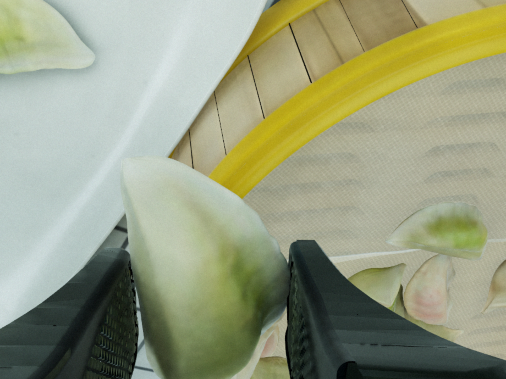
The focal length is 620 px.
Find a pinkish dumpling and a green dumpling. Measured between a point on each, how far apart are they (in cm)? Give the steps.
Pinkish dumpling: at (435, 300), depth ≈ 28.6 cm
Green dumpling: at (234, 289), depth ≈ 12.1 cm
Difference in the image plane ≈ 9.1 cm
Depth difference = 28.6 - 12.1 = 16.5 cm
Total distance = √(difference in the image plane² + depth difference²) = √(9.1² + 16.5²) = 18.8 cm
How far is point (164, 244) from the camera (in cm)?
11.3
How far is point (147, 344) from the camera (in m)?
0.143
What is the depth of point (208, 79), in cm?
21.9
